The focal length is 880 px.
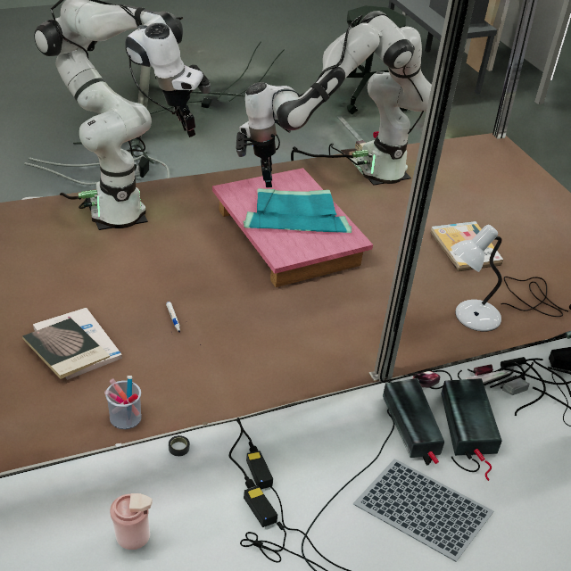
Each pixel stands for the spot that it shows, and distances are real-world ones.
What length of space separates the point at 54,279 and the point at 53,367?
432 mm

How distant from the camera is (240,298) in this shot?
9.083 ft

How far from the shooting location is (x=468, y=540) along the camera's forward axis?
2.140m

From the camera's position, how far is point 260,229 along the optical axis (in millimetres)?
2895

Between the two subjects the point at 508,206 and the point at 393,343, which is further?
the point at 508,206

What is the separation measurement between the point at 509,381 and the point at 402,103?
3.736 feet

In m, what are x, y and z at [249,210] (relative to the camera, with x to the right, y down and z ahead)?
(-0.122, -0.255, 2.977)

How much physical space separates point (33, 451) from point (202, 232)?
105.1 centimetres

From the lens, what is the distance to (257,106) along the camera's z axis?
2826 millimetres

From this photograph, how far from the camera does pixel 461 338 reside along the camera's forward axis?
2704 mm

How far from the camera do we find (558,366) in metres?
2.638

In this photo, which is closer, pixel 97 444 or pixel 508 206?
pixel 97 444

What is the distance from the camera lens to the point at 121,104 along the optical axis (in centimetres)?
281.6

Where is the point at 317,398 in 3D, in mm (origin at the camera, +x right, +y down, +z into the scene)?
(89, 317, 2475)

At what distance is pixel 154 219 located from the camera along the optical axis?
305.7 cm

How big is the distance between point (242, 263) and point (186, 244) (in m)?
0.208

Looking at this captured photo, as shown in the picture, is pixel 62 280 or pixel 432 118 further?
pixel 62 280
